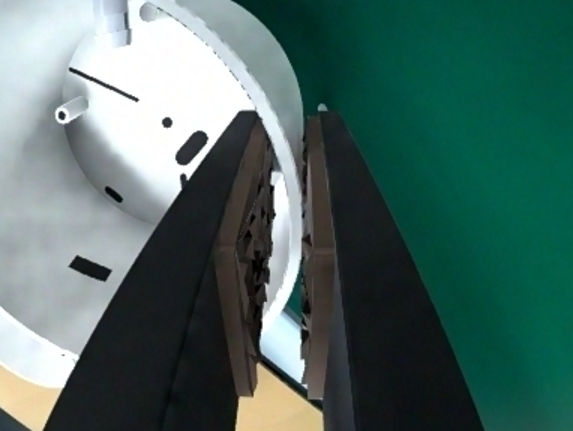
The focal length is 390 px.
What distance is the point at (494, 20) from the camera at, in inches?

6.0 in

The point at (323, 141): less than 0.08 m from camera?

yes

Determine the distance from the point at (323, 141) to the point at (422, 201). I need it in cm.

16.0 cm

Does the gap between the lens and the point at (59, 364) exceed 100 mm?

yes

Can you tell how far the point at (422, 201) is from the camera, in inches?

8.1 in

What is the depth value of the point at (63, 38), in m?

0.091 m

